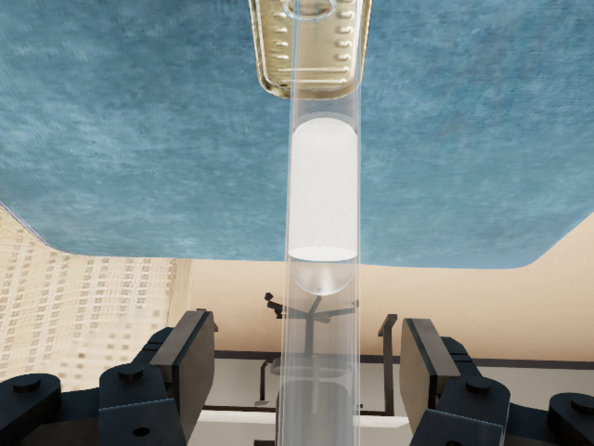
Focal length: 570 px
Tell me the distance from the viewpoint to the clear tube at (320, 209). Report lengths in inches. Round it. Use a full sentence.
Measured from the camera, the clear tube at (320, 209) is 6 inches away.
Give the 3D distance separating point (53, 430) and the clear tube at (320, 209). Report lengths in inches. Round it. Use a full sentence.
The estimated distance from the clear tube at (320, 209) to point (53, 430) is 3 inches.
What's the depth of point (181, 124) in this frame, in inches? Round it. Use a full sentence.
From the viewpoint of this photo, point (181, 124) is 20 inches away.
Looking at this photo, is point (574, 21) farther from the camera than point (441, 89)? Return a boolean.
False
